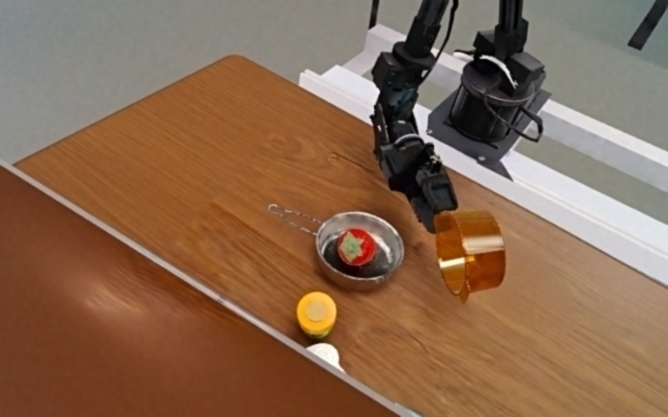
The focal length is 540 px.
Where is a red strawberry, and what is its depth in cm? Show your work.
Location: (361, 249)
Endpoints: (338, 246), (375, 246)
Span in pixels = 375 - 338 = 37 px
Physical span: about 4.0 cm
Distance = focal length * physical span / span in pixels = 540 * 4.0 / 37 = 58.4 cm
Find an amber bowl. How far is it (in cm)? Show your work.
Location: (468, 257)
Endpoints: (465, 210), (476, 291)
Span in pixels = sqrt((476 - 465)^2 + (291 - 210)^2) = 82 px
Physical span: about 7.7 cm
Distance = focal length * physical span / span in pixels = 540 * 7.7 / 82 = 50.7 cm
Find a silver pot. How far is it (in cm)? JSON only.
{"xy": [390, 242], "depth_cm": 61.5}
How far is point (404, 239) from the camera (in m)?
0.64
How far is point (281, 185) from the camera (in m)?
0.67
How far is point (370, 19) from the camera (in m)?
0.96
